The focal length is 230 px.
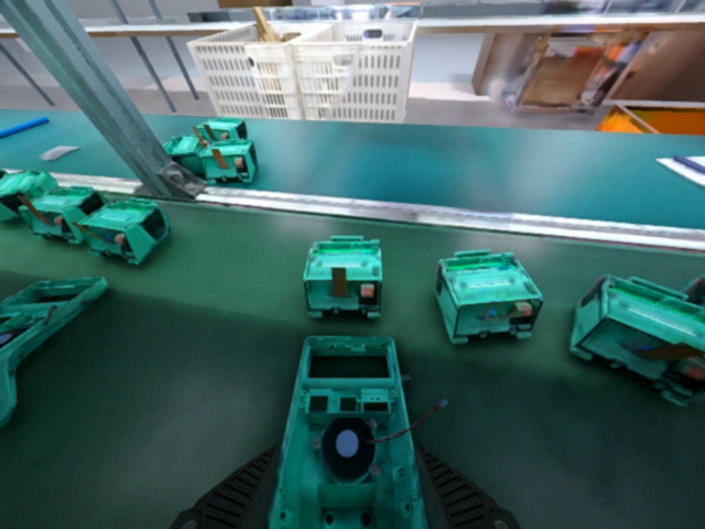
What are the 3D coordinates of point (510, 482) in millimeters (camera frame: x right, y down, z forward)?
(107, 147, 157)

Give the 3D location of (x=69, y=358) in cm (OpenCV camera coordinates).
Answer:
(-27.1, 9.0, 22.3)

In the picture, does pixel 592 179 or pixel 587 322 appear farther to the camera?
pixel 592 179

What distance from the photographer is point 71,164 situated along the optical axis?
0.461 metres

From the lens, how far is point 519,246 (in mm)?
290

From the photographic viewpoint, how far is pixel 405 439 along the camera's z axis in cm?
14.8

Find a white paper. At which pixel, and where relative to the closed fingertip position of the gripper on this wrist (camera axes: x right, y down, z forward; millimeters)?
(682,169), offset (526, -273, 219)

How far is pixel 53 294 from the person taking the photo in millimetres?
266

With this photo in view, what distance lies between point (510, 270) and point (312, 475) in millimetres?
221

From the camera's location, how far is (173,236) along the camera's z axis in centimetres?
32.7

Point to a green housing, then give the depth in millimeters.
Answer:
(370,452), 150 millimeters

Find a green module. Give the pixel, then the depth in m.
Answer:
[510, 308], 0.200 m

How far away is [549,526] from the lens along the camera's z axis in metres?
0.144

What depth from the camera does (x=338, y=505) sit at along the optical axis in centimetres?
14.6

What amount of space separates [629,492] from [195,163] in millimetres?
593

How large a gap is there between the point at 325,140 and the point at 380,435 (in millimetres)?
507

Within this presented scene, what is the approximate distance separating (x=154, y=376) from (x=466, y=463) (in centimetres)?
26.6

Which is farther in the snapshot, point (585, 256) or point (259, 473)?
point (585, 256)

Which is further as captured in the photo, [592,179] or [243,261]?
[592,179]

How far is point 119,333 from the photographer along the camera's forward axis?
237 mm
